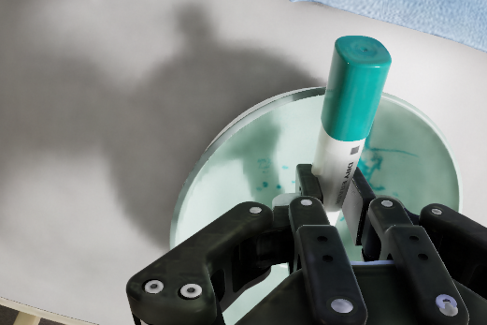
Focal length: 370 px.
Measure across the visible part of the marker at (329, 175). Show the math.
Physical span ~ 1.8 cm
Edges: (311, 169), (350, 182)
Apparent span = sqrt((350 - 311)**2 + (182 - 169)**2) = 41 px
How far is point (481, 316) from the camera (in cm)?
7.6
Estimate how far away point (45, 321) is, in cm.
126.7
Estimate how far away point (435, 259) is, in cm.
8.9
